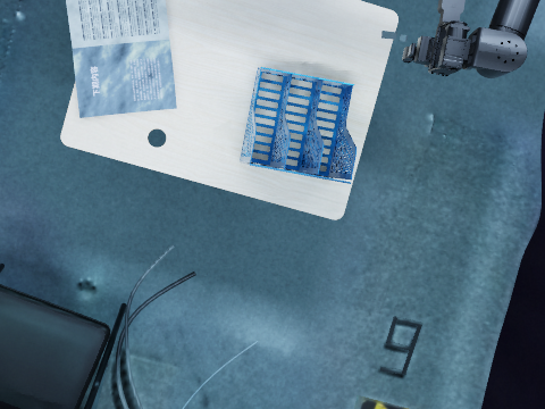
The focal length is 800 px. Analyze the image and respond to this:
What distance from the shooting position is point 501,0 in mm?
1606

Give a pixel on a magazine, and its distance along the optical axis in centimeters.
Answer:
(132,30), 210.9 centimeters

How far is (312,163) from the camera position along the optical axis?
200.9 cm

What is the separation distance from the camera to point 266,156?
2180mm

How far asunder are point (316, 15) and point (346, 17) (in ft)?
0.28

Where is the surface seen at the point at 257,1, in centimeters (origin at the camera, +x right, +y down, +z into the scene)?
(-4.2, -54.9, 215.3)

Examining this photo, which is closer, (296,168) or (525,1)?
(525,1)

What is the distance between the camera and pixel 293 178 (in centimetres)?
219.3

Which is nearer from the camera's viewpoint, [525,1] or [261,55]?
[525,1]

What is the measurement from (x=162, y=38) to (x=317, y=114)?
0.47m

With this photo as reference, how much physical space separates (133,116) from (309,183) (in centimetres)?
51.3

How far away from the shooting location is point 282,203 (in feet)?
7.20

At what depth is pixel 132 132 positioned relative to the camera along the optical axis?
2.13 meters

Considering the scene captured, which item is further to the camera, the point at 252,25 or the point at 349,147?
the point at 252,25

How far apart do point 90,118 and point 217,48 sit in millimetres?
391

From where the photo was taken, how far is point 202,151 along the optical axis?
2.16m

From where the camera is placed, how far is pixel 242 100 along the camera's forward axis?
2.16 m

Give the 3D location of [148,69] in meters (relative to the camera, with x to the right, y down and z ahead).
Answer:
(-0.332, -0.360, 2.118)
